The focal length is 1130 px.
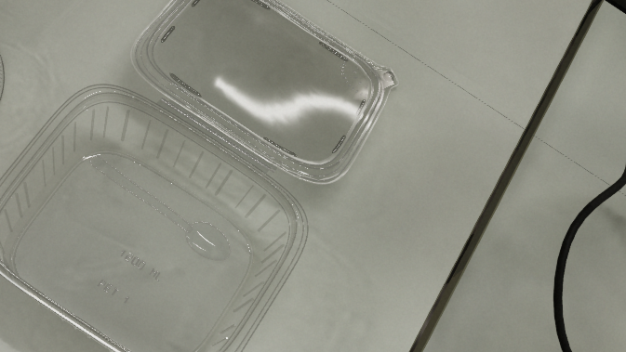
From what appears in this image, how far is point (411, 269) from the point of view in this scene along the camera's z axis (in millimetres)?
832

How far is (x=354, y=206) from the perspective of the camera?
2.754 ft

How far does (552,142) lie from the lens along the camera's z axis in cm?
91.7

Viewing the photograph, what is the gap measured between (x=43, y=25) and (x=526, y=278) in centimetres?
40.6

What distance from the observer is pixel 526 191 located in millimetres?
890

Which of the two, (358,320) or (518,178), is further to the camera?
(518,178)

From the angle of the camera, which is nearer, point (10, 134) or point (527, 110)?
point (10, 134)

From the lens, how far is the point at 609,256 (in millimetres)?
888

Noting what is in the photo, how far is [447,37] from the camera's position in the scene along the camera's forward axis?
93.0cm

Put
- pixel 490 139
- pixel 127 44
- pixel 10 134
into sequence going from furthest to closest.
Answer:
pixel 490 139, pixel 127 44, pixel 10 134

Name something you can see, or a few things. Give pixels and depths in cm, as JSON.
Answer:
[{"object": "clear plastic container", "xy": [305, 115], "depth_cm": 82.7}]

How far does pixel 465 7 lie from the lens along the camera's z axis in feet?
3.11

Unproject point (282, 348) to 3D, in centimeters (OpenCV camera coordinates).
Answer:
(-2.1, 11.9, 77.7)

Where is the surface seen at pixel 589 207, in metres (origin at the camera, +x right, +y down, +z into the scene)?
(0.182, 0.021, 0.746)

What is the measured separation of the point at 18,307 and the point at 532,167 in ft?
1.35

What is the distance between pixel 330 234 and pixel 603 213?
0.762ft

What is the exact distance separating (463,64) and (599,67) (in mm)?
128

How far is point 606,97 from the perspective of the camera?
0.95 meters
